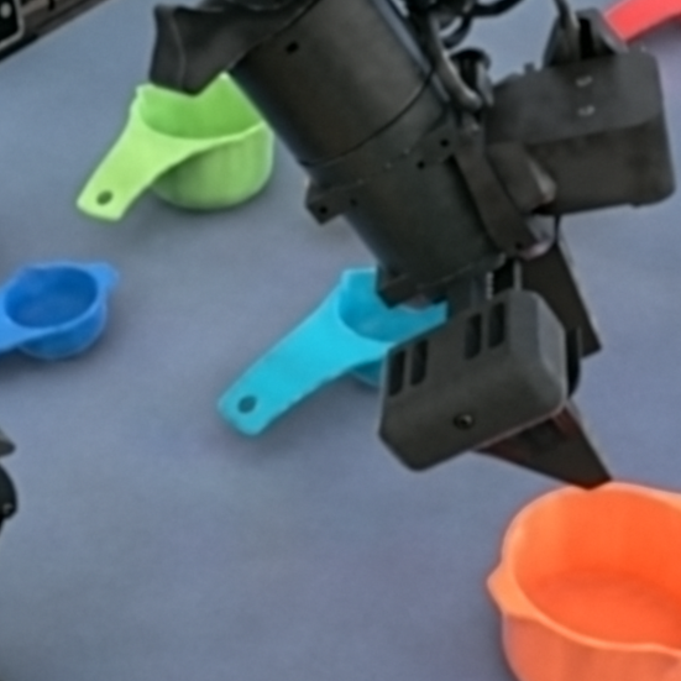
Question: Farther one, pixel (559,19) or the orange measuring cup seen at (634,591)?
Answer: orange measuring cup seen at (634,591)

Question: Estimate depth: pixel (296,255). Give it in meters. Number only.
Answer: 0.82

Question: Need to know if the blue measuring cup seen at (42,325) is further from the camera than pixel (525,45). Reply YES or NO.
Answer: NO

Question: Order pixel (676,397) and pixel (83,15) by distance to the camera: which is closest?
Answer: pixel (676,397)

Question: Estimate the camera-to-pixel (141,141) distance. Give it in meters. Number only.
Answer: 0.82

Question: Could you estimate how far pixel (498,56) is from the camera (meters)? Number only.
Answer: 1.01

